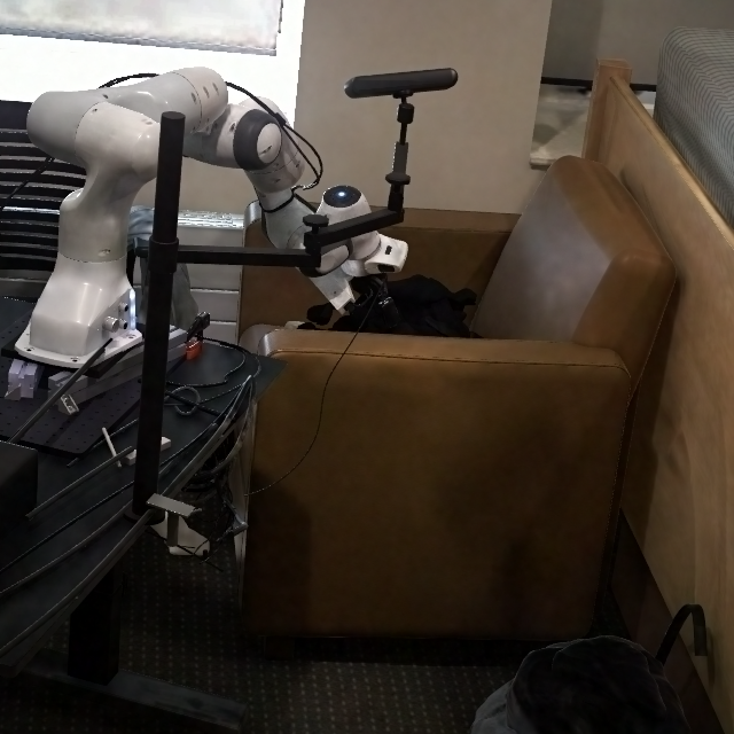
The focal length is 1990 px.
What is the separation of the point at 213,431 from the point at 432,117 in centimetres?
145.8

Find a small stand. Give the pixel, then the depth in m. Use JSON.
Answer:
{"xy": [172, 541], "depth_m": 2.824}

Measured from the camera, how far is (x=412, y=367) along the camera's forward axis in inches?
140.93

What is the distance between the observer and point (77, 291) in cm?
315.3

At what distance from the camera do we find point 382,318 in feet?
12.661

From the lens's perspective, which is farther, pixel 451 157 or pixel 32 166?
pixel 451 157

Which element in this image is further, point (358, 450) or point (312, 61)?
point (312, 61)

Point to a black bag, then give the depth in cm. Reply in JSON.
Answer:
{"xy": [626, 700], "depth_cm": 345.1}

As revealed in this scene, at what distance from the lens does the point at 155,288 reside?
8.829 ft

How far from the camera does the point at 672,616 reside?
12.135 ft

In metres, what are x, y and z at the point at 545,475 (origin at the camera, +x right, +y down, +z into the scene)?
(0.332, 0.202, 3.700)

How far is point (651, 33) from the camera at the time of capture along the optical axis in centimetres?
471.5

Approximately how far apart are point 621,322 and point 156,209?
128.6 cm

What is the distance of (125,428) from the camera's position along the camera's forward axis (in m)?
3.085

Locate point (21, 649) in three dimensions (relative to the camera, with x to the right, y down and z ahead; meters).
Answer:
(-0.439, 0.359, 2.519)

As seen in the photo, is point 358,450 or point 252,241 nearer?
point 358,450

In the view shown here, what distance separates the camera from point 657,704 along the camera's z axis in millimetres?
3430

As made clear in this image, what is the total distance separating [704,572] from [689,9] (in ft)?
5.580

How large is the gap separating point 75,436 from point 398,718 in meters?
1.025
